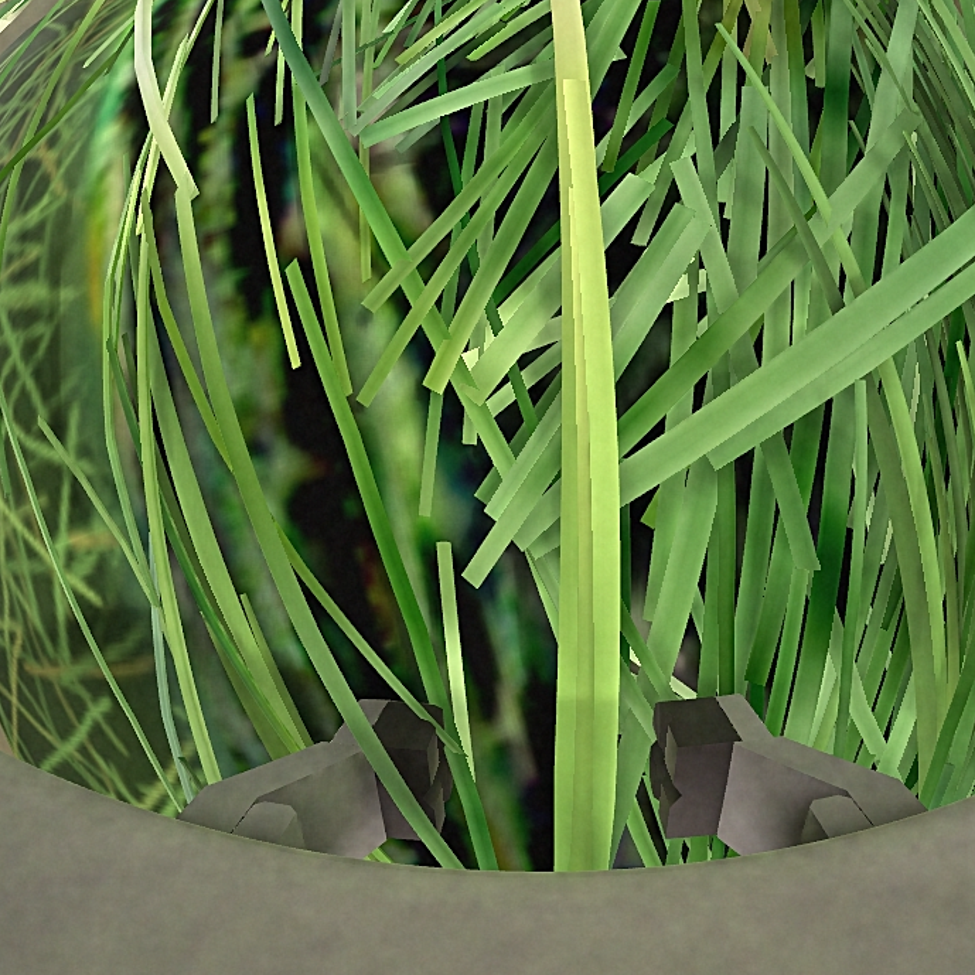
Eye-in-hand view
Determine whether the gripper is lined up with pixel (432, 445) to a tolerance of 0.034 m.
no
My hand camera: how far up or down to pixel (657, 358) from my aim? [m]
0.066 m up
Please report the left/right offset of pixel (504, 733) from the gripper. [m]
0.009 m left
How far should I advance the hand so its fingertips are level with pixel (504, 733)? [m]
0.006 m
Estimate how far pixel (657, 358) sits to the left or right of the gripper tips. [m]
0.020 m right
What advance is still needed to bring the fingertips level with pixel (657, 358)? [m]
0.020 m
